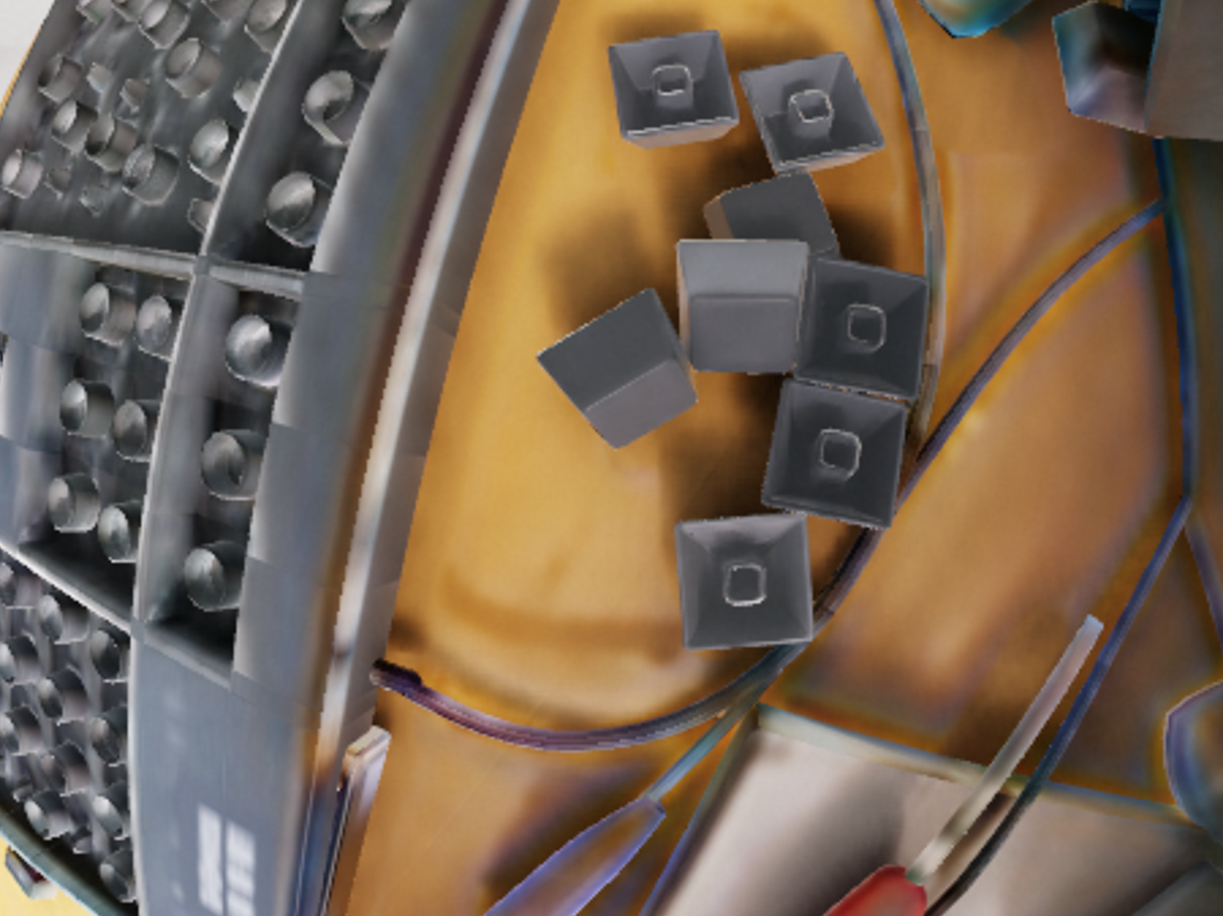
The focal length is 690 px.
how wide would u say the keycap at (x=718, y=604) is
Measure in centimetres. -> Around 1.8 centimeters
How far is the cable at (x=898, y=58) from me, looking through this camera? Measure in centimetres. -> Around 9.8 centimeters
